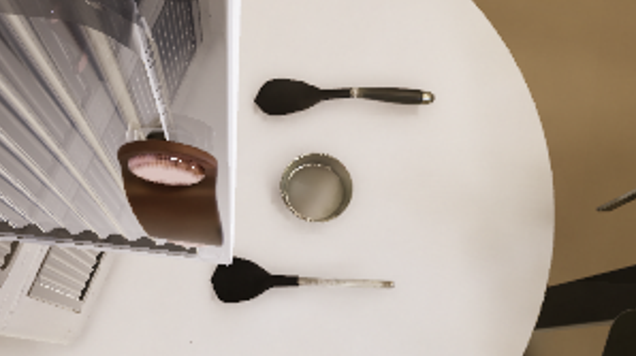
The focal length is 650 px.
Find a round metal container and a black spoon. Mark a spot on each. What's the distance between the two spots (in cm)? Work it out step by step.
Round metal container: at (312, 175), depth ≈ 87.7 cm
Black spoon: at (287, 92), depth ≈ 89.1 cm
Difference in the image plane ≈ 11.9 cm
Depth difference = 89.1 - 87.7 = 1.4 cm
Total distance = √(difference in the image plane² + depth difference²) = √(11.9² + 1.4²) = 12.0 cm
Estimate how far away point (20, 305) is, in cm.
58.9
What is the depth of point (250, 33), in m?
0.93
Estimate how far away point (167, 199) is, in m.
0.14
